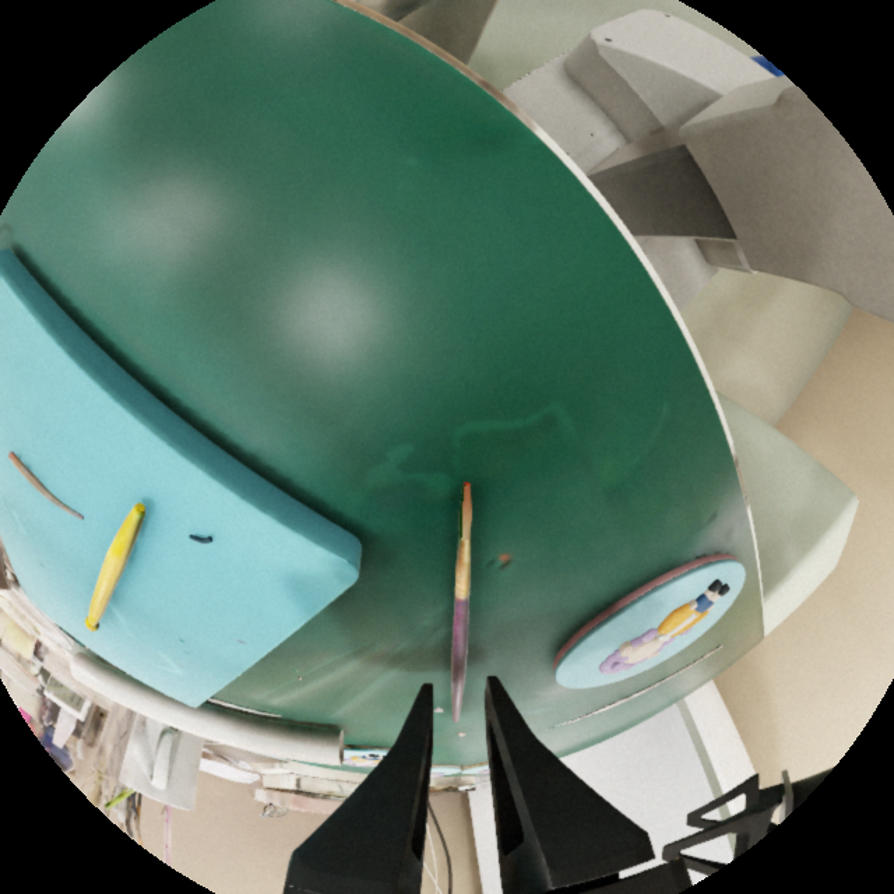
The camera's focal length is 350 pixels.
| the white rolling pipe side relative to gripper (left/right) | left |
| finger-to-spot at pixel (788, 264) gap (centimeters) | 39 |
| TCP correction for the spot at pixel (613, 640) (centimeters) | 6 to the right, 1 up |
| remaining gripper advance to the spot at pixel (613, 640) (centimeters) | 1 |
